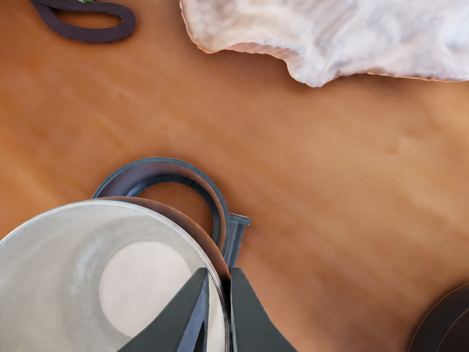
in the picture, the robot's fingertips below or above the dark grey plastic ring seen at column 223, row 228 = below
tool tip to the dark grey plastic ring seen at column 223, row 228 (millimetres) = 66
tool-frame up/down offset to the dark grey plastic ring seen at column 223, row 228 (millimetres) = 20 down
